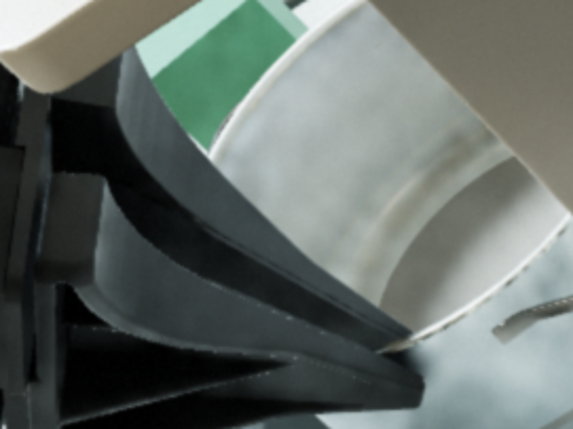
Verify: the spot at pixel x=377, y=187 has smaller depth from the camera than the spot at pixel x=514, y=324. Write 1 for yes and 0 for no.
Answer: 0
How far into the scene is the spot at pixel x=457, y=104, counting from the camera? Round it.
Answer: The spot at pixel x=457, y=104 sits about 77 centimetres away.
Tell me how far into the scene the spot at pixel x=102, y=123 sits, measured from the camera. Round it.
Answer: It's 60 centimetres away.
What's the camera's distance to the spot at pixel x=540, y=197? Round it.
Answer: 75 centimetres.
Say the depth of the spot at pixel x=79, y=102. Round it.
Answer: Roughly 59 centimetres.
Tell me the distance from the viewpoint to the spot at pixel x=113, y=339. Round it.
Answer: About 65 centimetres from the camera.
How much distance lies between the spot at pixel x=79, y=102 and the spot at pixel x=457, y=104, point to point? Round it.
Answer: Roughly 19 centimetres.
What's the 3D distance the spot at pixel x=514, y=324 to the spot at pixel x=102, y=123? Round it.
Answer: 11 centimetres
